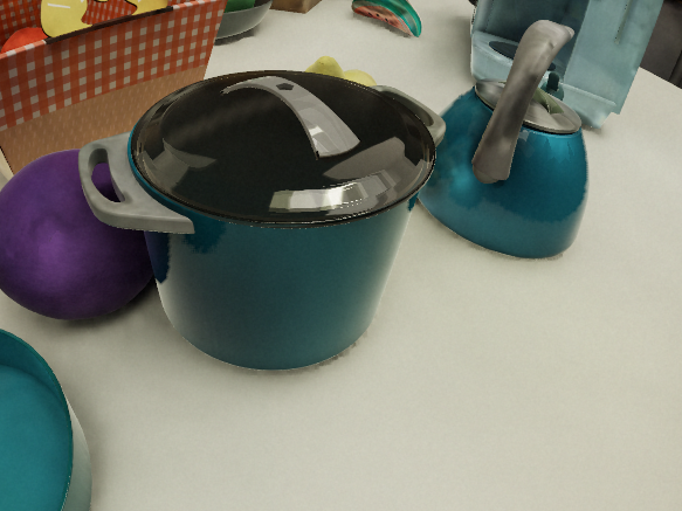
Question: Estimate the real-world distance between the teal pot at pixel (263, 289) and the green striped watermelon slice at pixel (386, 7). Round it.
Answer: 58 centimeters

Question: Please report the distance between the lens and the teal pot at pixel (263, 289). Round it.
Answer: 15 centimeters

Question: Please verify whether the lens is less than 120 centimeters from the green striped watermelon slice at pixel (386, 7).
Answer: Yep

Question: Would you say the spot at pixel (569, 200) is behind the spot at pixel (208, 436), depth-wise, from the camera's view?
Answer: Yep

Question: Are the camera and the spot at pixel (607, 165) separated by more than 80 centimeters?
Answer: Nope

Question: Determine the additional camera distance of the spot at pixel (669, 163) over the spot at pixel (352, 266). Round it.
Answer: 29 centimeters

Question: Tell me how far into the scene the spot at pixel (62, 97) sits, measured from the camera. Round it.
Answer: 22 centimeters

